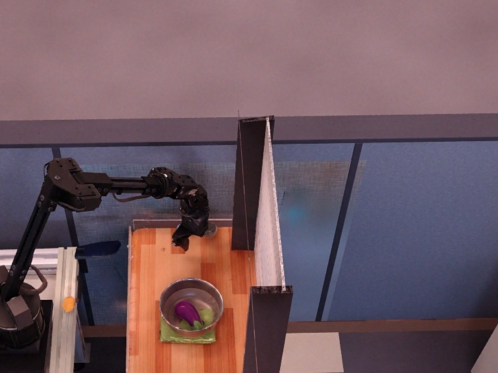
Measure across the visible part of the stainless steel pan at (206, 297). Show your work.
Real size ≈ 12.0 cm
Edge pixels: (169, 284), (212, 328)
Size in the image = √((212 − 169)² + (328 − 284)²) = 62 px
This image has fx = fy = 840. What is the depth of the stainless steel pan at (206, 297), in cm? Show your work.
Distance = focal length × real size / size in the image = 840 × 12.0 / 62 = 162.6 cm
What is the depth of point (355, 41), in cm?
286.4
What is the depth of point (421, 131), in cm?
161.7
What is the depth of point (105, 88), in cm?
272.7
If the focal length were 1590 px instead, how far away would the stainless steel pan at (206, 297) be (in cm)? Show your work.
Distance = focal length × real size / size in the image = 1590 × 12.0 / 62 = 307.7 cm
